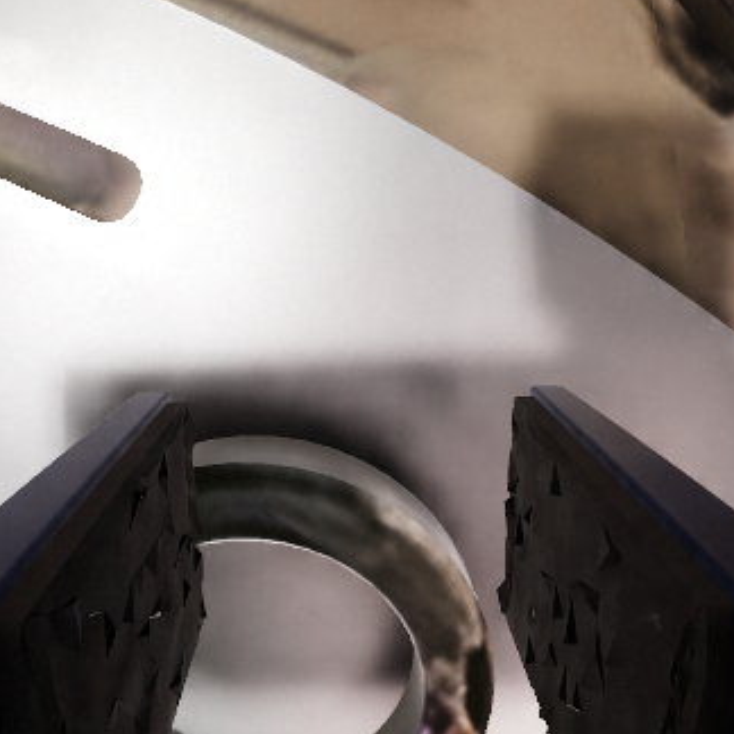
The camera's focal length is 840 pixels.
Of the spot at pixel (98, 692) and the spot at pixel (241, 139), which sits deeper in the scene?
The spot at pixel (241, 139)
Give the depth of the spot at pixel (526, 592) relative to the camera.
~78 millimetres
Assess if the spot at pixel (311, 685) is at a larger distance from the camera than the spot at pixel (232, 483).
Yes
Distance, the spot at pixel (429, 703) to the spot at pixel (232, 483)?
~41 millimetres
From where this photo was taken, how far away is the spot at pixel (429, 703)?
~109 millimetres
